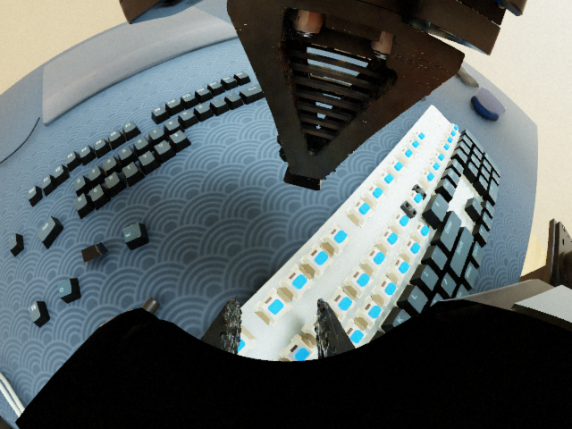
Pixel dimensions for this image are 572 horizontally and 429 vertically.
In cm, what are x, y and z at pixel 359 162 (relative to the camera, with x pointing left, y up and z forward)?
(-7.3, 5.1, 23.6)

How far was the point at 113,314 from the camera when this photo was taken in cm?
14.2

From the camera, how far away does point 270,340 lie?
0.406ft

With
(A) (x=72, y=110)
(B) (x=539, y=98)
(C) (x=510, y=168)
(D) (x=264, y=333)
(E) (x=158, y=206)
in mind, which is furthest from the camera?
(B) (x=539, y=98)

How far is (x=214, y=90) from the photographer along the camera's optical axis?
0.257 metres

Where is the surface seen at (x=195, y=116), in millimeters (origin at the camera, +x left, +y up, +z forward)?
(93, 100, 231)

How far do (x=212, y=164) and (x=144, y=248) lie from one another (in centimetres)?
9.3

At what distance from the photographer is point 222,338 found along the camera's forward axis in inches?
3.36

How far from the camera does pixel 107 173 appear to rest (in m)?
0.189

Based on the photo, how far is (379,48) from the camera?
0.173 feet

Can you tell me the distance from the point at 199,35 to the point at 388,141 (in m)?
0.350

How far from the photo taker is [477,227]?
183mm

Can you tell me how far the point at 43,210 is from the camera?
16.8cm

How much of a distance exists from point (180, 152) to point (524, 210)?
451mm

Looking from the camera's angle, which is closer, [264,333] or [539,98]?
[264,333]

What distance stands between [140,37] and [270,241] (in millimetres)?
445
